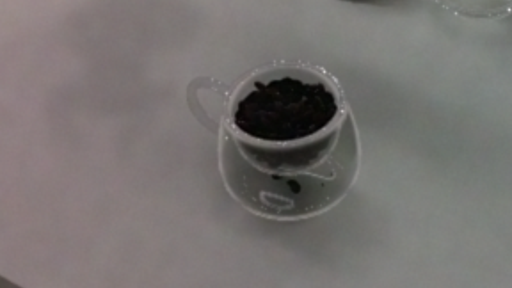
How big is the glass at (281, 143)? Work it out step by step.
Actual span ≈ 12.0 cm
Opposite edges: (256, 66), (306, 218)
Apparent span = √((306 − 256)² + (218 − 66)²) = 160 px
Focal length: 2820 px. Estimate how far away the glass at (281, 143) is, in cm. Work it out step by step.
Depth = focal length × actual span / apparent span = 2820 × 12.0 / 160 = 211.5 cm
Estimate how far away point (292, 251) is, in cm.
206.2
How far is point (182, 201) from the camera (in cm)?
210.4
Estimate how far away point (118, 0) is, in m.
2.277
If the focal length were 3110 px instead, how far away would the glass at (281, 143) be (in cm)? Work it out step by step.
Depth = focal length × actual span / apparent span = 3110 × 12.0 / 160 = 233.2 cm
